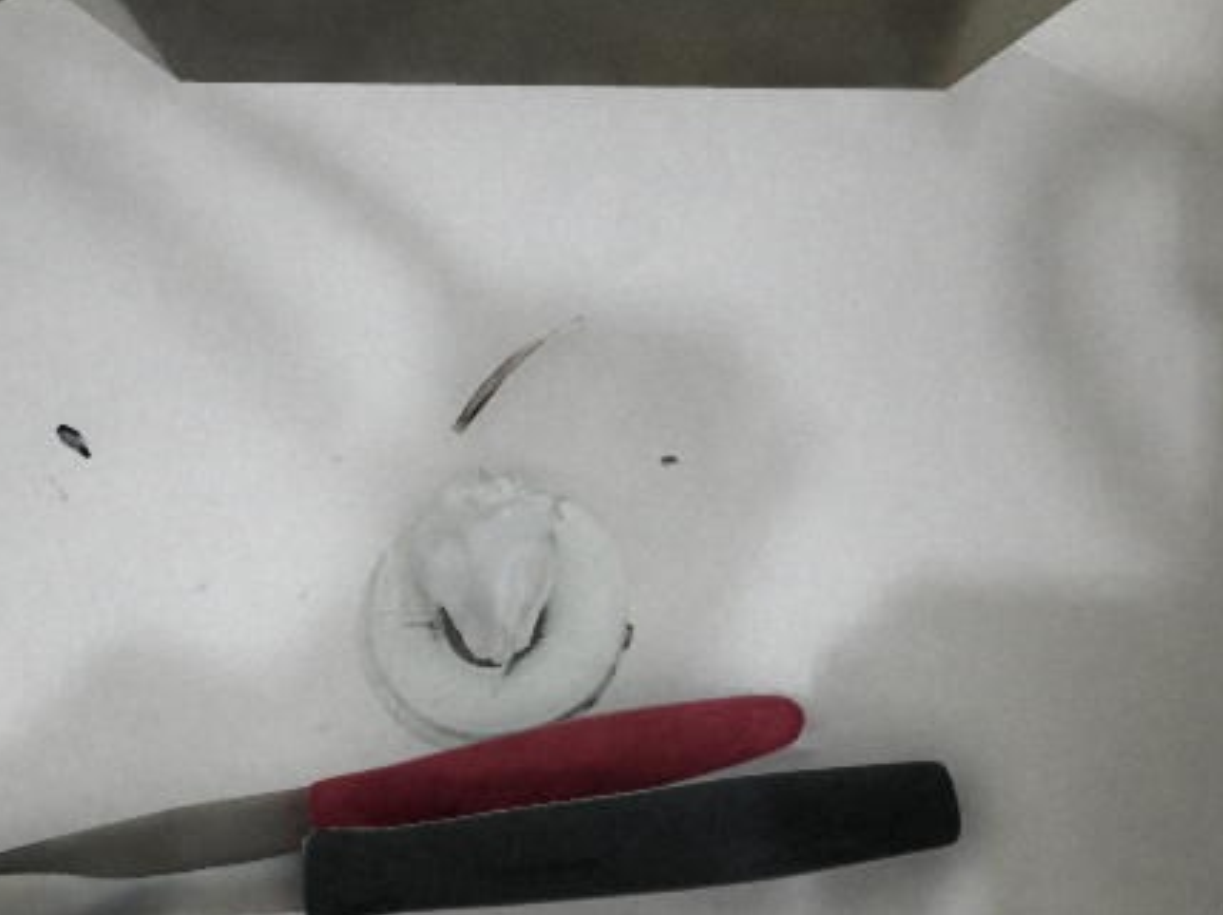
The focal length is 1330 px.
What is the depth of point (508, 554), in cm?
29.0
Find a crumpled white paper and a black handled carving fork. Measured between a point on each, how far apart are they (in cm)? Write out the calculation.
Crumpled white paper: pixel (491, 537), depth: about 29.2 cm
Black handled carving fork: pixel (608, 853), depth: about 24.0 cm
Difference in the image plane: about 6.5 cm
Depth difference = 29.2 - 24.0 = 5.2 cm
Total distance = sqrt(difference in the image plane^2 + depth difference^2) = sqrt(6.5^2 + 5.2^2) = 8.3 cm
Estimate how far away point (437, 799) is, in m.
0.26
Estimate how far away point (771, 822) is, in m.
0.24
